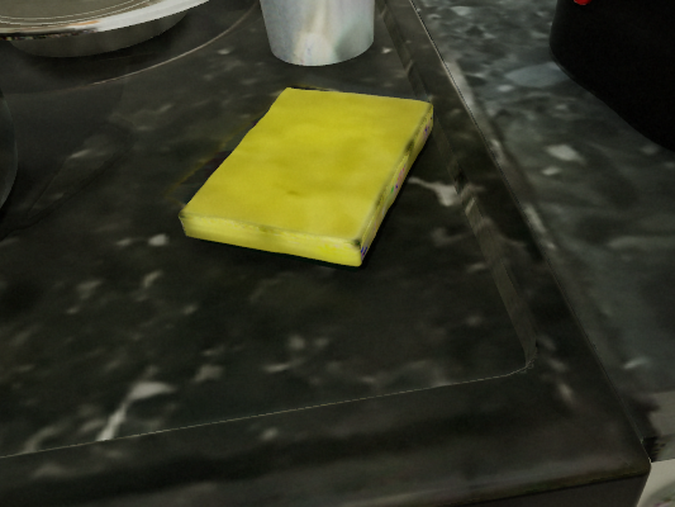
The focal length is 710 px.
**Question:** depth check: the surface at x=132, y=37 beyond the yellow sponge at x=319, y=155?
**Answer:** yes

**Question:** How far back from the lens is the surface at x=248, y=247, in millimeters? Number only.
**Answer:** 310

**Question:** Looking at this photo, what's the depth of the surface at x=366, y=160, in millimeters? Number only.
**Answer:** 324

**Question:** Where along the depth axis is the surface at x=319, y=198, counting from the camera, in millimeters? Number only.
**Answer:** 306

